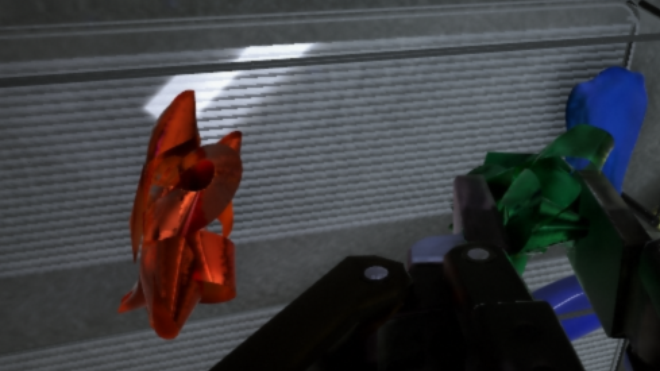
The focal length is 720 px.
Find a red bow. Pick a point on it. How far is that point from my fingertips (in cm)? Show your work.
Where the fingertips would meet: at (526, 212), depth: about 17.2 cm
Red bow: at (207, 184), depth: about 18.1 cm
Ahead = object depth - fingertip depth = 18.1 - 17.2 = 0.9 cm
Right of the fingertips: about -7.9 cm
Down from the fingertips: about -0.7 cm
Total distance = sqrt(ahead^2 + right^2 + down^2) = sqrt(0.9^2 + (-7.9)^2 + (-0.7)^2) = 8.0 cm
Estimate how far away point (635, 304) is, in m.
0.134
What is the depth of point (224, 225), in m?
0.201
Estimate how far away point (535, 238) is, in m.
0.152
